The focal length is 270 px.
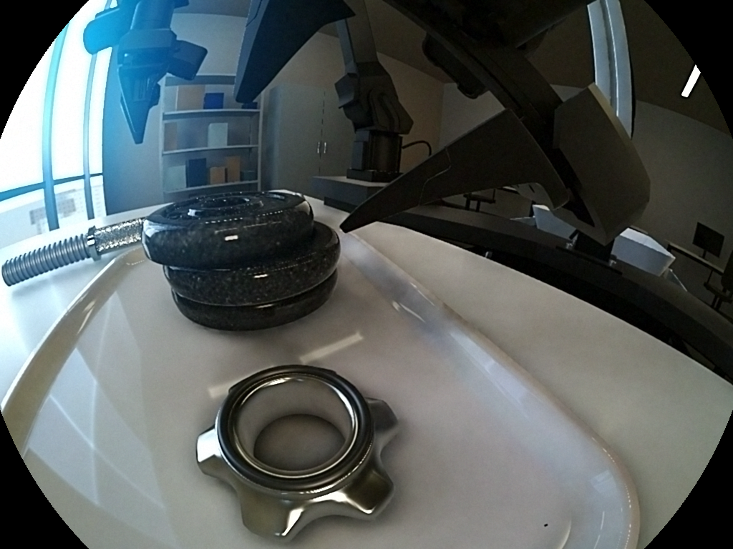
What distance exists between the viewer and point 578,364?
0.319 feet

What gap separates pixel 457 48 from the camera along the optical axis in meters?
0.064

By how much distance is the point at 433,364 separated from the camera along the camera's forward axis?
95mm

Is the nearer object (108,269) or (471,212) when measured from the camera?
(108,269)

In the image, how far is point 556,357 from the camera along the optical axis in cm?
10.3

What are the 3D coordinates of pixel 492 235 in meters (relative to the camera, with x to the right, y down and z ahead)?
(0.130, -0.041, 0.257)

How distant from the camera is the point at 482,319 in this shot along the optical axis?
0.133 m

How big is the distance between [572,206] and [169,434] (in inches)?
5.75

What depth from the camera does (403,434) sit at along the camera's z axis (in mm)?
67

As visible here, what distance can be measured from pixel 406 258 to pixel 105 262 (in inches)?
10.48

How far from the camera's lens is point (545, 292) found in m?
0.170

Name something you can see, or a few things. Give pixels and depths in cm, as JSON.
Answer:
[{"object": "silver dumbbell bar", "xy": [84, 243], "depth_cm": 14.0}, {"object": "black plate", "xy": [298, 268], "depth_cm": 10.0}, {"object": "silver collar nut", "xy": [373, 422], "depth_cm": 5.4}]

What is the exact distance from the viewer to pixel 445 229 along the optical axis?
28.2 cm

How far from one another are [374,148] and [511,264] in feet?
0.740

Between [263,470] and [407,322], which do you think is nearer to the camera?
[263,470]

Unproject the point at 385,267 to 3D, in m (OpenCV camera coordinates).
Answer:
(0.011, -0.004, 0.160)

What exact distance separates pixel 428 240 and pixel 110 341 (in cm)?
26.3

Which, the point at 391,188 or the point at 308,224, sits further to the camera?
the point at 308,224
